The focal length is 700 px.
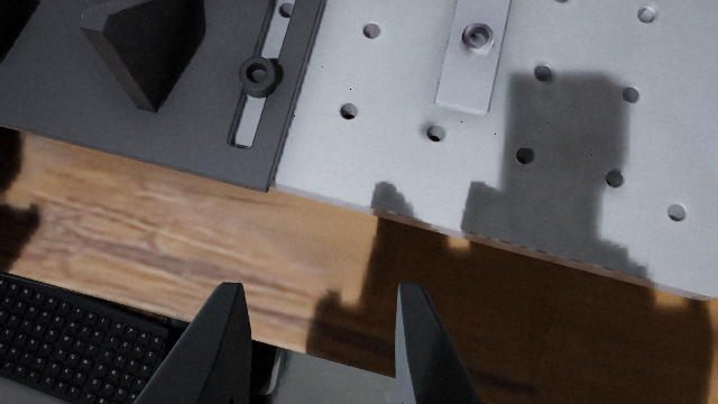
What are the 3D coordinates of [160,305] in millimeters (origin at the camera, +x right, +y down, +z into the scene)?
(-56, 29, 197)

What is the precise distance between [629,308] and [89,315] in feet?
2.876

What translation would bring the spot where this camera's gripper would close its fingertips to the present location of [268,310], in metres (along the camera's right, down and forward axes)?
(-0.020, 0.015, 0.098)

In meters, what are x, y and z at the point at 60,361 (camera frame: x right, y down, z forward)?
(-0.402, 0.215, 0.936)

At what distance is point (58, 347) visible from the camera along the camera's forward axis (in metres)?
0.940

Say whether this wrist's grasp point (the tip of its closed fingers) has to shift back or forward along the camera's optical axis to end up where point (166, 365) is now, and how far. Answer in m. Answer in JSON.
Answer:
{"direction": "back", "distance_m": 0.023}

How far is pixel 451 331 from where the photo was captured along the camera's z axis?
0.195 m

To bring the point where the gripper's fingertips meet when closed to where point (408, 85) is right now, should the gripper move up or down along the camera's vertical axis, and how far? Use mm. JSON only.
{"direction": "up", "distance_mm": 48}

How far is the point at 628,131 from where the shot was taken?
193mm

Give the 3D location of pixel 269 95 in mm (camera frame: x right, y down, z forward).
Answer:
(-24, -29, 190)

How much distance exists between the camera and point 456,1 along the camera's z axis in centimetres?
20.0

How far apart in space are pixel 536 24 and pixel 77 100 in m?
0.130

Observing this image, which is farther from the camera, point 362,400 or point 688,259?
point 362,400

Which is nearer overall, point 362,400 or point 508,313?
point 508,313

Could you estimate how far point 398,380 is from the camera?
9.5 centimetres

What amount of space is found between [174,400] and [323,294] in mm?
128

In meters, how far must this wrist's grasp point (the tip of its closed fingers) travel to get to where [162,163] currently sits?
0.102

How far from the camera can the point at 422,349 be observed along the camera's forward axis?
7.9 cm

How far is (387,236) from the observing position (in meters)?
0.201

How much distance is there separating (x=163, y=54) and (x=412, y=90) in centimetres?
6.8

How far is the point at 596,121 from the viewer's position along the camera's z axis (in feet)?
0.635

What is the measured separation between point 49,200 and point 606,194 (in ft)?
0.520

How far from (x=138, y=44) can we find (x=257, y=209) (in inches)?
2.33

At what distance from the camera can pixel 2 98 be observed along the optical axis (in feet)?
0.622
